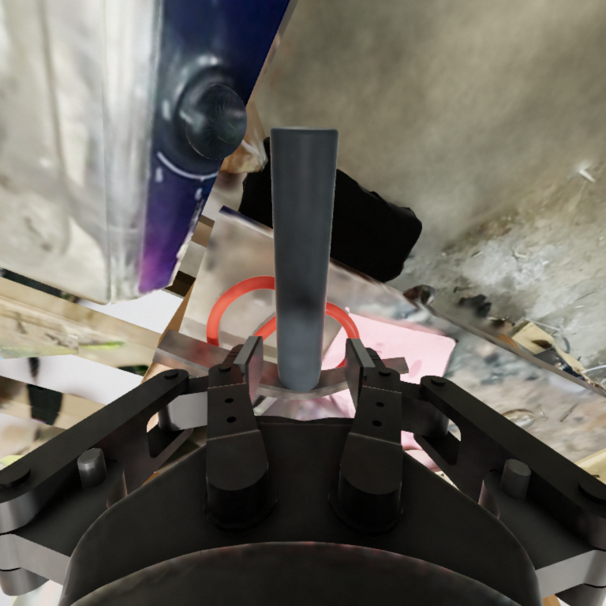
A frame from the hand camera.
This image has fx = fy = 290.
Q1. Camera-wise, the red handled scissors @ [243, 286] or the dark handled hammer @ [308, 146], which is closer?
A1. the dark handled hammer

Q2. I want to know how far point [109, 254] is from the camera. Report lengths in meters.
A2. approx. 0.176 meters

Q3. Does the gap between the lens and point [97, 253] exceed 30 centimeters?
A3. no

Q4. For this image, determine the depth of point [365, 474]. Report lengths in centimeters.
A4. approx. 5.5 centimeters

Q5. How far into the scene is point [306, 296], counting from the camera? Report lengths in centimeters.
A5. approx. 15.7 centimeters

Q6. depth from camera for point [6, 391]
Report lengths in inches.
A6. approx. 11.5 inches

